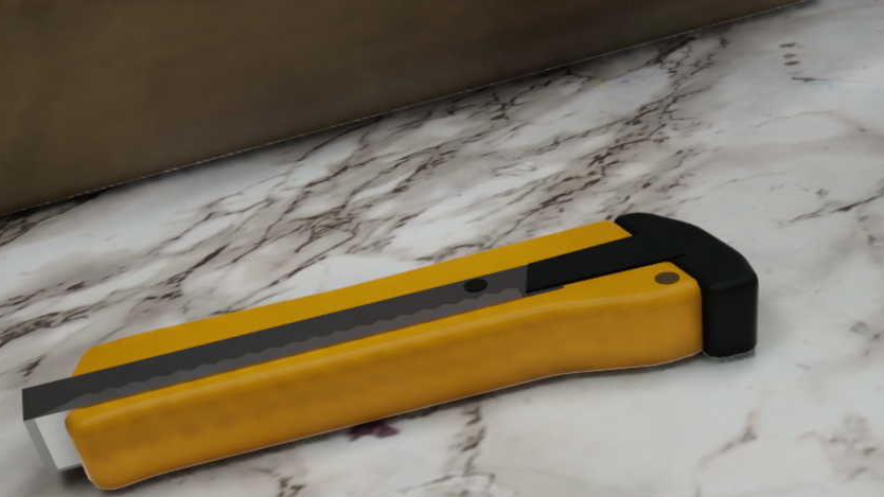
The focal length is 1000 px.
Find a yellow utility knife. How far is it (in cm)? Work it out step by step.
Location: (652, 314)
Endpoints: (25, 425), (753, 269)
Span in pixels = sqrt((753 - 25)^2 + (425 - 269)^2) = 745 px
True span ≈ 12.9 cm
Distance from the camera = focal length * true span / span in pixels = 1000 * 12.9 / 745 = 17.3 cm
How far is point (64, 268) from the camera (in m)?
0.257
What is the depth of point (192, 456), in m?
0.174
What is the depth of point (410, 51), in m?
0.315
